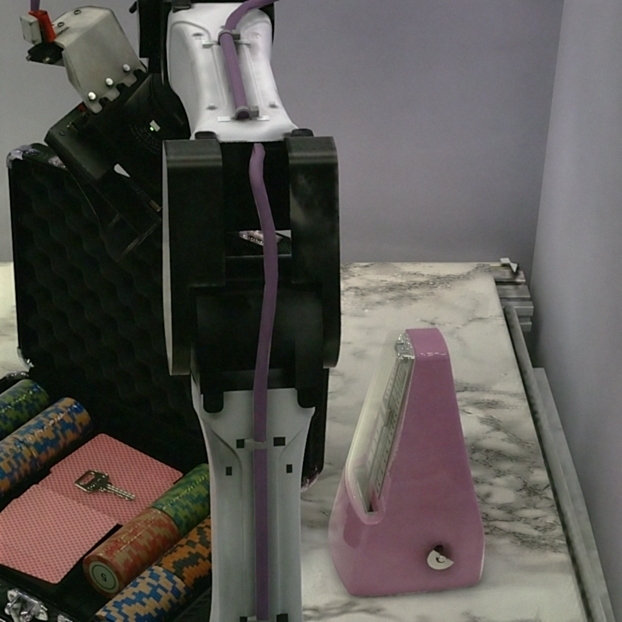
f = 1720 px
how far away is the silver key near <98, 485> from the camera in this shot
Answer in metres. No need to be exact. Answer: 1.3 m.
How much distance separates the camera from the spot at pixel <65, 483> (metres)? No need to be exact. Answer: 1.3 m.
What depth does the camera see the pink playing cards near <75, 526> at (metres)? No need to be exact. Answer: 1.3 m.
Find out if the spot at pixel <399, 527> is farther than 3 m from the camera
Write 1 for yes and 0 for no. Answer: 0
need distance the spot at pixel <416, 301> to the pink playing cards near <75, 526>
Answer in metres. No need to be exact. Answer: 0.5 m.
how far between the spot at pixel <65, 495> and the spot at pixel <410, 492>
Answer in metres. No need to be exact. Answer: 0.3 m.
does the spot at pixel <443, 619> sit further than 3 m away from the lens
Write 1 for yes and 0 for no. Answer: 0
